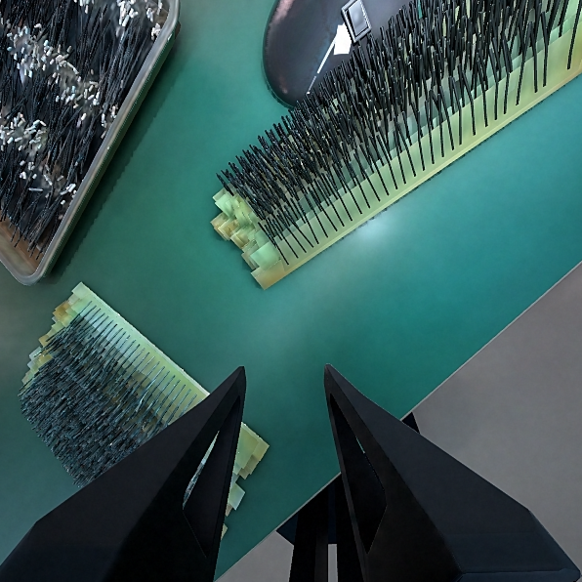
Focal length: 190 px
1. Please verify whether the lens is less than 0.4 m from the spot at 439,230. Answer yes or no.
yes
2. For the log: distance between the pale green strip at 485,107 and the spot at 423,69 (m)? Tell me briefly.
Roughly 0.057 m in a straight line.
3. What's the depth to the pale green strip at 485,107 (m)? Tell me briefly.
About 0.154 m from the camera.
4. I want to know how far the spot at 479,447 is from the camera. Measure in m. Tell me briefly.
Roughly 0.756 m from the viewpoint.
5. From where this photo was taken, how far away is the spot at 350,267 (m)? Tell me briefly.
Around 0.179 m.
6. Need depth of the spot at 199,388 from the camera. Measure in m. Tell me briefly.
About 0.200 m.
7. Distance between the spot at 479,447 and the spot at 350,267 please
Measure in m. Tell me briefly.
Estimated: 1.142 m.
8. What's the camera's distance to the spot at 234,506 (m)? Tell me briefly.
Roughly 0.178 m from the viewpoint.
